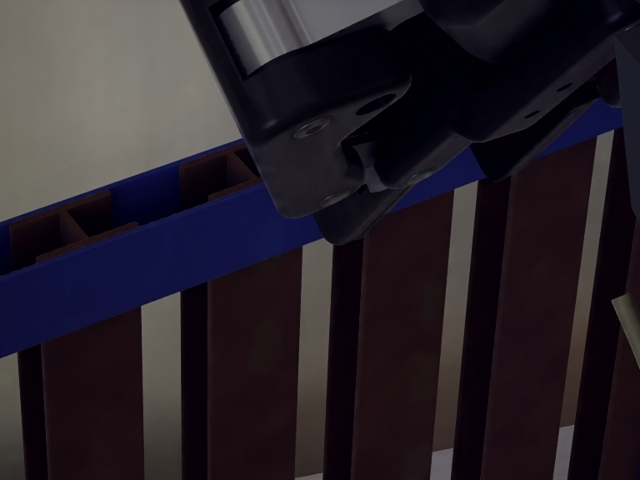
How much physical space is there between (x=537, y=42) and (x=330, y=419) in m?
0.183

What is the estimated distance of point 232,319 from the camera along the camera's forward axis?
18.11 inches

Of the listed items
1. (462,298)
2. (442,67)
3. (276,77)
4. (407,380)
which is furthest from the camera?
(462,298)

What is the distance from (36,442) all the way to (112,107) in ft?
0.775

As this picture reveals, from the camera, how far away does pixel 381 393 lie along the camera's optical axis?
498mm

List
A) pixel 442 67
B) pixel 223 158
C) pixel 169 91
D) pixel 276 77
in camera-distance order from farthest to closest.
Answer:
pixel 169 91 → pixel 223 158 → pixel 442 67 → pixel 276 77

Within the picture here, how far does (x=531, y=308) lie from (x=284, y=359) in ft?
0.203

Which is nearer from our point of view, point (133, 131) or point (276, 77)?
point (276, 77)

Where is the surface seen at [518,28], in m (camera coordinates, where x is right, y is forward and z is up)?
(0.027, 0.330, 0.029)

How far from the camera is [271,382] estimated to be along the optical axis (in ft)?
1.564

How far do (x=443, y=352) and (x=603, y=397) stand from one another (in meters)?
0.227

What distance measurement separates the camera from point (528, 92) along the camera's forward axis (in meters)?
0.343

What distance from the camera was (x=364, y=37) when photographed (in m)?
0.318

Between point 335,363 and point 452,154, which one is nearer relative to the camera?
point 452,154

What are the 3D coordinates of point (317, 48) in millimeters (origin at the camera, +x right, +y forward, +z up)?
(0, 316, 25)

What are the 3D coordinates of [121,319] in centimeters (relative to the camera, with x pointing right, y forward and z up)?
(-3.6, 44.3, -1.4)

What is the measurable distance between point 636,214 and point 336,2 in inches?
3.20

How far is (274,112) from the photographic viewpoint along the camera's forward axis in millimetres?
313

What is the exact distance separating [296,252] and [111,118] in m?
0.242

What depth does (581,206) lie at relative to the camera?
1.635ft

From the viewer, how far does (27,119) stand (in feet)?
2.243

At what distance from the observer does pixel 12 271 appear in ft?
1.438
